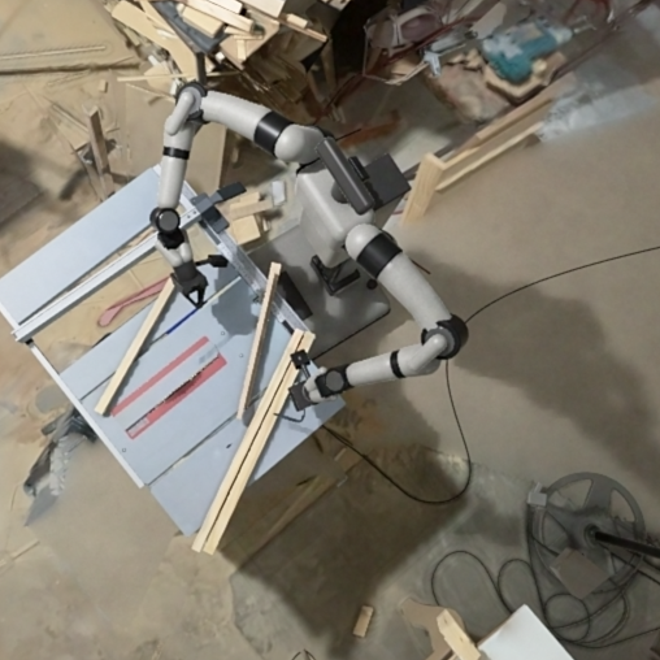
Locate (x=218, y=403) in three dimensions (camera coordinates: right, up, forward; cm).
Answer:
(-30.6, -20.3, 203.3)

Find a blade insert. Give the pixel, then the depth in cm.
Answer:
[202, 351], 204.7 cm

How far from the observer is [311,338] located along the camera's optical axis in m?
2.06

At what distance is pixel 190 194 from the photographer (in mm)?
2121

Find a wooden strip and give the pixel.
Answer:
[291, 377]

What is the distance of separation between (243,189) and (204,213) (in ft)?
0.45

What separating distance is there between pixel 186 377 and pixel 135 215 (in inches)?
19.17

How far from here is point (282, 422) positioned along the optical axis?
204.6 cm

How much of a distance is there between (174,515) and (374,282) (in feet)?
4.02

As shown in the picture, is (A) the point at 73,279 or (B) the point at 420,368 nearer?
(B) the point at 420,368

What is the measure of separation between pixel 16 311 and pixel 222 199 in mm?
650

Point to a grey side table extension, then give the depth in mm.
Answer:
(105, 238), 2060 mm

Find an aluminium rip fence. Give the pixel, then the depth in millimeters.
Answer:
(46, 316), 1967 millimeters

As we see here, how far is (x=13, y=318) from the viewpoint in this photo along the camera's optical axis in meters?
2.00

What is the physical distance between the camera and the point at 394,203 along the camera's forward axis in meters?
1.90

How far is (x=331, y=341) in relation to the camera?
9.201ft

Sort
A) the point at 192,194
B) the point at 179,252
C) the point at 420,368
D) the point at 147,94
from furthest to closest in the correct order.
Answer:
the point at 147,94
the point at 192,194
the point at 179,252
the point at 420,368

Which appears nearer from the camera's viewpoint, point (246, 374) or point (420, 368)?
point (420, 368)

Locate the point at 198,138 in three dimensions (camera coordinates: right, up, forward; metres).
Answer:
(-0.472, 0.686, 2.617)

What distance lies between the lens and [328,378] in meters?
1.73

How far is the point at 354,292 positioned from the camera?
2832 millimetres
